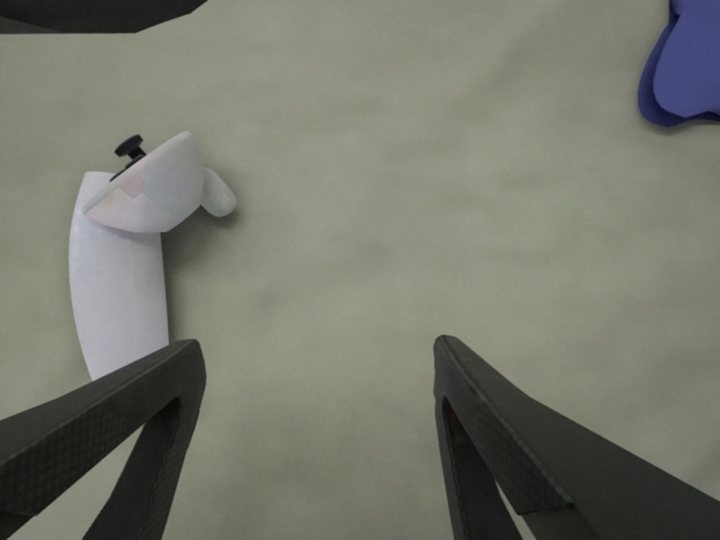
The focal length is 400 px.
- the spot at pixel 124,202 distance from lens: 0.147 meters
- the white vr controller at 102,254 distance from lens: 0.161 meters
- the spot at pixel 105,253 distance from lens: 0.162 meters
- the spot at pixel 495,501 distance from lens: 0.079 meters
- the spot at pixel 194,148 distance from lens: 0.164 meters
